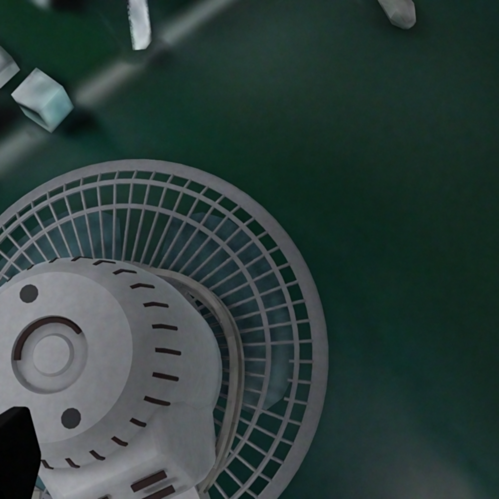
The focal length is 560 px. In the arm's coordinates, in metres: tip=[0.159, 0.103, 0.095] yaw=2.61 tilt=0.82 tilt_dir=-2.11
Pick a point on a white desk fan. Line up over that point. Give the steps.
White desk fan: at (135, 376)
Going straight down, the gripper lands at: (270, 447)
Error right in the picture ≈ -0.043 m
Error up in the picture ≈ 0.019 m
Picture right, in the arm's axes = (cos(yaw), sin(yaw)) = (cos(2.61), sin(2.61)) = (-0.862, 0.507)
Picture up, in the arm's axes = (-sin(yaw), cos(yaw)) = (-0.507, -0.862)
Move = error right × picture right + error up × picture up = -0.043 × (-0.862, 0.507) + 0.019 × (-0.507, -0.862) = (0.027, -0.038) m
Target = tip + move = (0.159, 0.103) + (0.027, -0.038) = (0.186, 0.065) m
Length of the move = √(0.027² + (-0.038)²) = 0.047 m
Lined up before the move (within 0.02 m)? 0.047 ≥ 0.02, so no
